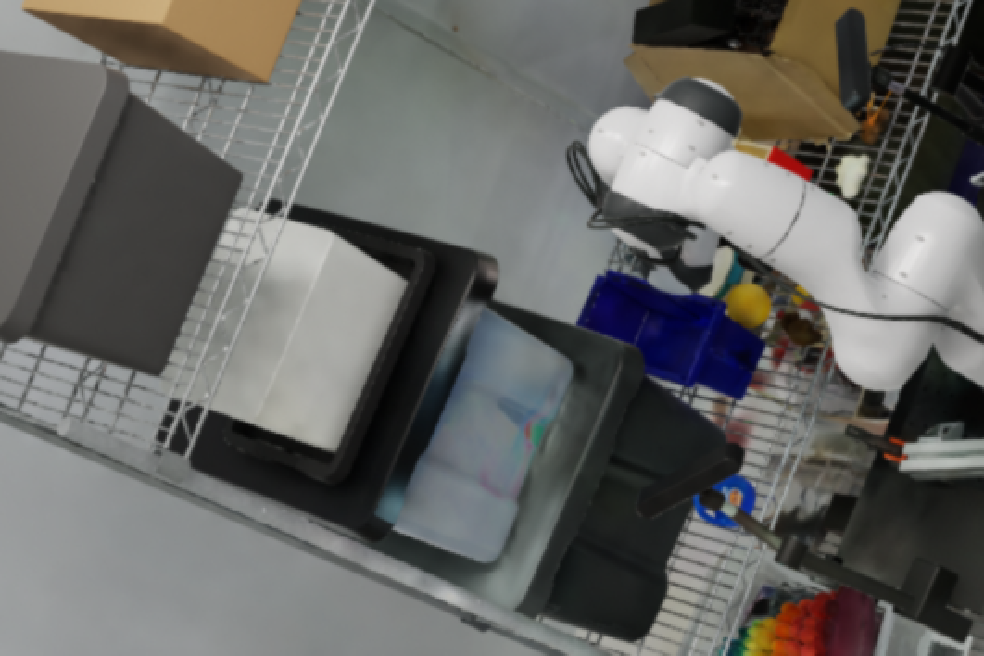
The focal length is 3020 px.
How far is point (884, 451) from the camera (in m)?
4.12
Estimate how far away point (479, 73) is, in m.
5.31
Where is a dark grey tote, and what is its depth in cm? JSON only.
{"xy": [32, 176], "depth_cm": 366.6}
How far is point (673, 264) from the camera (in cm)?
393.5
